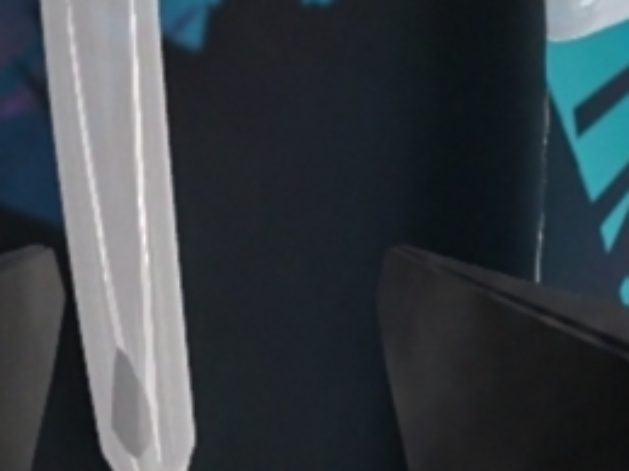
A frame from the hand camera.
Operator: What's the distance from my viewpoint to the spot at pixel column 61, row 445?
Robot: 0.118 meters
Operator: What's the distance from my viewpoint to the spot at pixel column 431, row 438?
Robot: 0.080 meters
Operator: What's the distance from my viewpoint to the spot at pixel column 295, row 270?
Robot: 0.140 meters
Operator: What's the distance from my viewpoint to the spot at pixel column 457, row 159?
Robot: 0.149 meters
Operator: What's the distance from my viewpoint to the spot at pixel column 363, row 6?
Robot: 0.133 meters
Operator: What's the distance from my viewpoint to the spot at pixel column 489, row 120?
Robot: 0.144 meters
